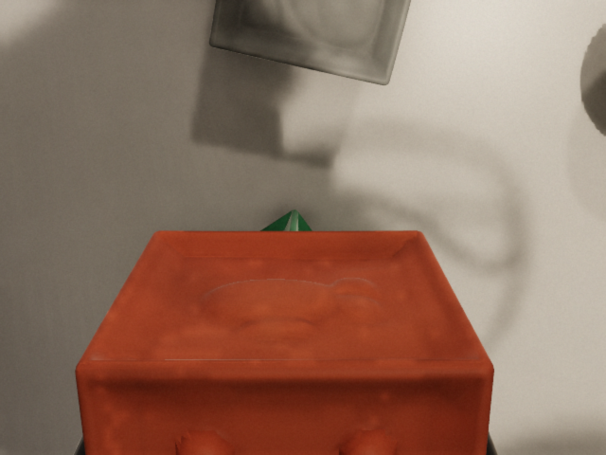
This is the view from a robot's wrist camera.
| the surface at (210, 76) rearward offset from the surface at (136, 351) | 17 cm |
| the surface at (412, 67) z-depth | 26 cm |
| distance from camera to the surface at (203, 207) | 28 cm |
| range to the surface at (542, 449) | 31 cm |
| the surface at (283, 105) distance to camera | 27 cm |
